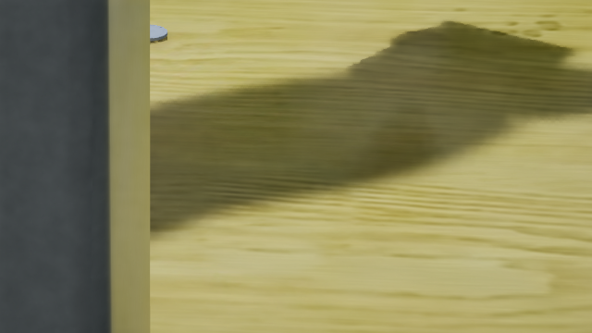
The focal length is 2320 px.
Compare the depth of the spot at pixel [223, 38] and the spot at pixel [377, 223]; which is closer to the camera?
spot at pixel [377, 223]

Work out how far the spot at pixel [329, 73] is from the camera's viewpoint. Measure in m. A rough figure will do. Leave out the unit.
1.09

Depth estimate for the spot at pixel [361, 228], please. Measure in m. A rough figure will do. Leave out the unit.
0.93

The spot at pixel [138, 282]: more than 0.3 m from the lens or not? Yes or no?
Yes

depth check: the spot at pixel [247, 325] vs the spot at pixel [350, 119], which is farther
spot at pixel [350, 119]

